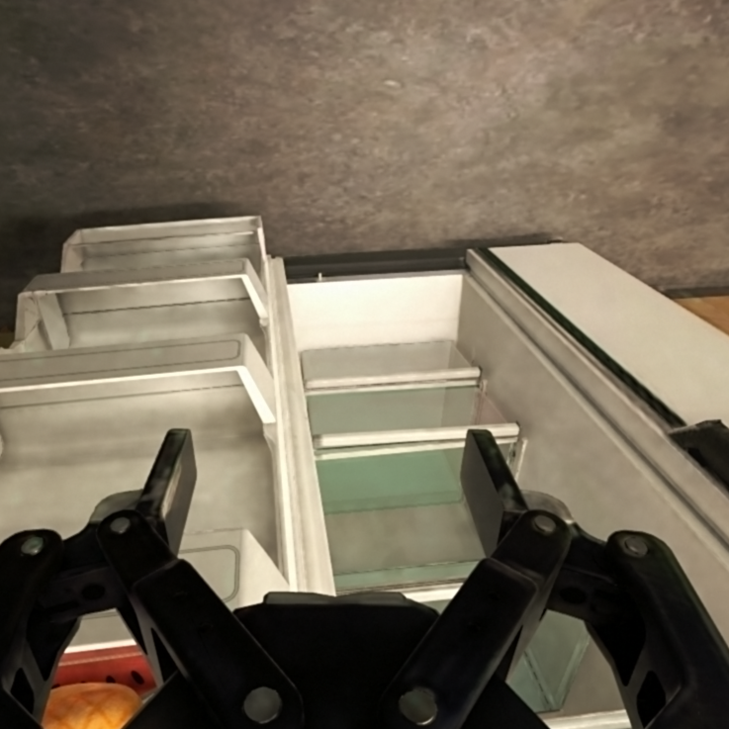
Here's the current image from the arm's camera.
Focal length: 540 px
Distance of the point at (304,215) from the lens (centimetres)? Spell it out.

one hundred fifty-one centimetres

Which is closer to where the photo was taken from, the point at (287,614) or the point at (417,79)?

the point at (287,614)

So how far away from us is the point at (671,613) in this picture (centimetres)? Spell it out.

eleven centimetres

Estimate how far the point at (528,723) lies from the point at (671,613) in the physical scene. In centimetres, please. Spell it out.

four centimetres

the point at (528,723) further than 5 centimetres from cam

yes

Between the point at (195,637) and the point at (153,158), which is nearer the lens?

the point at (195,637)

